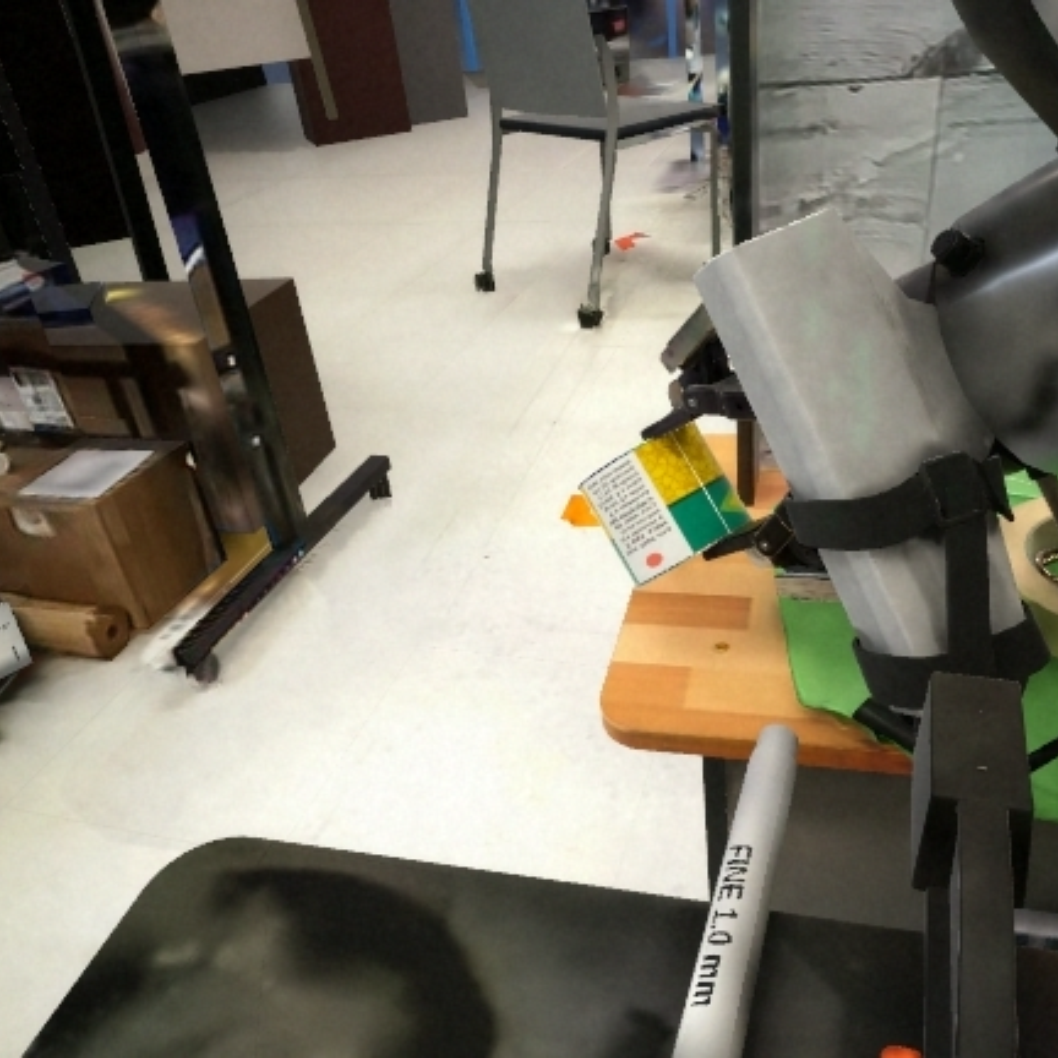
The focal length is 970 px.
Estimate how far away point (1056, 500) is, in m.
0.31
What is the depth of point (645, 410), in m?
2.09
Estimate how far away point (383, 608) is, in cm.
154.1
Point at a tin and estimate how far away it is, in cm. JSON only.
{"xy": [650, 503], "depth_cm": 42.9}
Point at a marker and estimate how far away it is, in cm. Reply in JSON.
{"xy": [743, 880], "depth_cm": 19.6}
